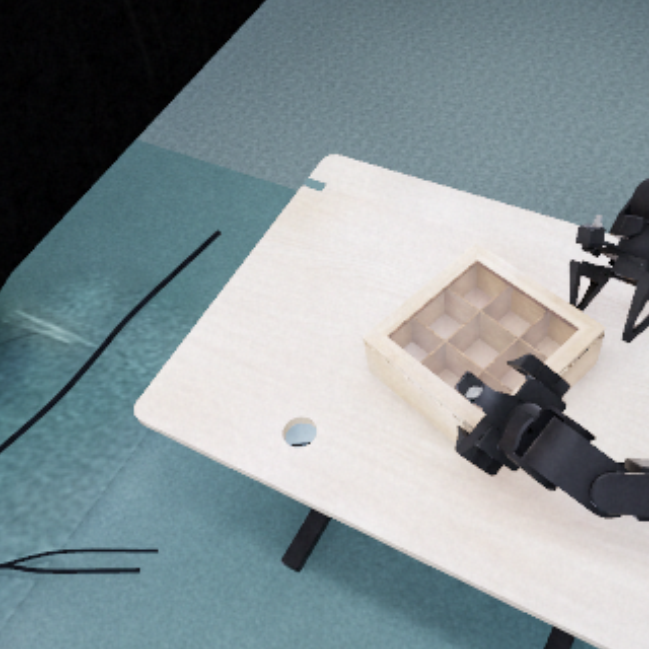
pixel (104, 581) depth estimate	1.66 m
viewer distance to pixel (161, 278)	2.16 m
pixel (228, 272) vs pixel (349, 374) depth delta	1.00 m
